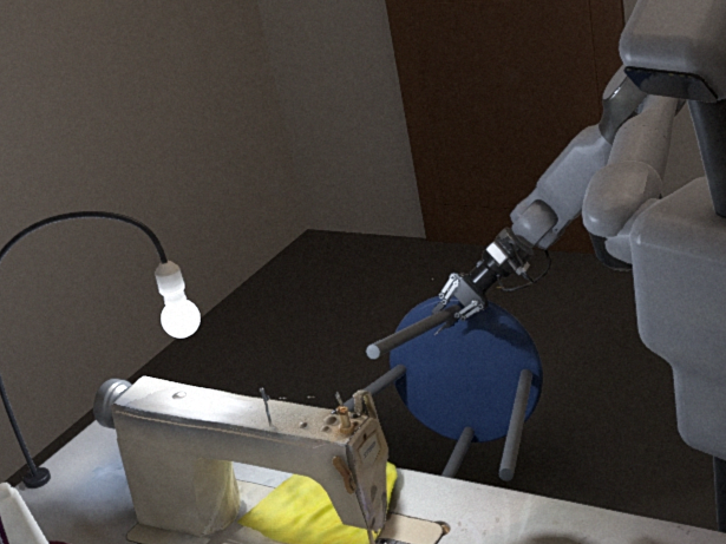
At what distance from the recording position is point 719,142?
148.7cm

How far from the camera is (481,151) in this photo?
4138 millimetres

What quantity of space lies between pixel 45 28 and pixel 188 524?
6.935 feet

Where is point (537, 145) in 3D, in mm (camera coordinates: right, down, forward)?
(597, -432, 4013)

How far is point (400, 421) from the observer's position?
3399 millimetres

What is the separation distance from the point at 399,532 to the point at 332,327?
88.73 inches

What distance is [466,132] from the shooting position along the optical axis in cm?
413.0

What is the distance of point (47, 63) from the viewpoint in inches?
137.67

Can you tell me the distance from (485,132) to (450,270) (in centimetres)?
50.7

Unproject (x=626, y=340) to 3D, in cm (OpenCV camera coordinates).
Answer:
(80.0, 20.8, 357.5)

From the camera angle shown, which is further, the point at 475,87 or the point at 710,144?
the point at 475,87

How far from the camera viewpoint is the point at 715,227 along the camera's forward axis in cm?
153.4

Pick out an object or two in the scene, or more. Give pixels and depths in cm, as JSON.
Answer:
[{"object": "beige sewing machine", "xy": [196, 441], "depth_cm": 171.0}, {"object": "stool", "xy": [438, 385], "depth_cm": 243.3}]

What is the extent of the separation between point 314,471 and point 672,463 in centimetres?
165.3

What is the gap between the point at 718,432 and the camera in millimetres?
1672

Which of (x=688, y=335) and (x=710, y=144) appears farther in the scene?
(x=688, y=335)

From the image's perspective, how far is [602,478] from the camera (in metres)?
3.01
